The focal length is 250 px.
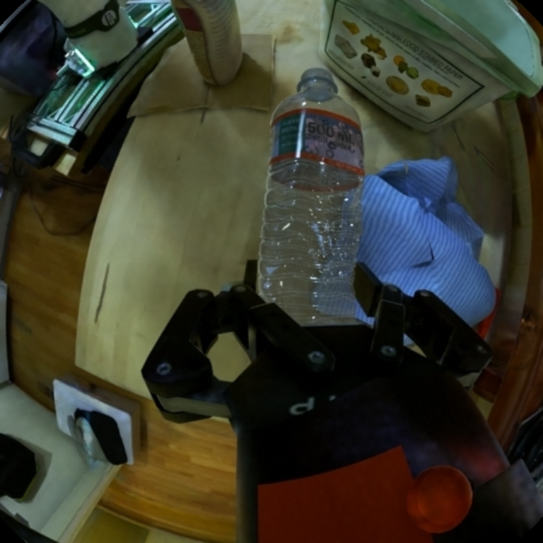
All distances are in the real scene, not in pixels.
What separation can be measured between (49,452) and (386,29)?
2.038m

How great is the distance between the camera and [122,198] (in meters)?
0.275

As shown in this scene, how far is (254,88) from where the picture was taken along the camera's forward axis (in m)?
0.278

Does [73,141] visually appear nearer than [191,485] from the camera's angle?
Yes

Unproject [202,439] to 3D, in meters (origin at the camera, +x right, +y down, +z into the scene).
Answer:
(-0.387, 0.942, 1.162)

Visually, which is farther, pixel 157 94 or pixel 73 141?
pixel 73 141

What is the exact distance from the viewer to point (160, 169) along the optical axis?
0.909ft

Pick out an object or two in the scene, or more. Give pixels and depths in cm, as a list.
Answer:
- black rounded strip (100, 421): 94.8 cm
- flat brown sheet (255, 60): 27.8 cm

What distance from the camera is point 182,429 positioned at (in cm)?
115.6

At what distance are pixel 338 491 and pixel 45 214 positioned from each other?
5.957ft

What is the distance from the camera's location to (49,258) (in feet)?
3.613

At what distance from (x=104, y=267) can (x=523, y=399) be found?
1.715 feet

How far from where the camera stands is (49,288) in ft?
3.617

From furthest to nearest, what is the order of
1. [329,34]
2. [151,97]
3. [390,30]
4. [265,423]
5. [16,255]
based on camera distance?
[16,255]
[151,97]
[329,34]
[390,30]
[265,423]

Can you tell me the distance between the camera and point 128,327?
27.6 centimetres

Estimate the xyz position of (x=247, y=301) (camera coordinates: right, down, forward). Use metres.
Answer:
(-0.011, 0.013, 0.111)

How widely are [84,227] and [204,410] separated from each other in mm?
1478

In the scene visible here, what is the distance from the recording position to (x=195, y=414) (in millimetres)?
79
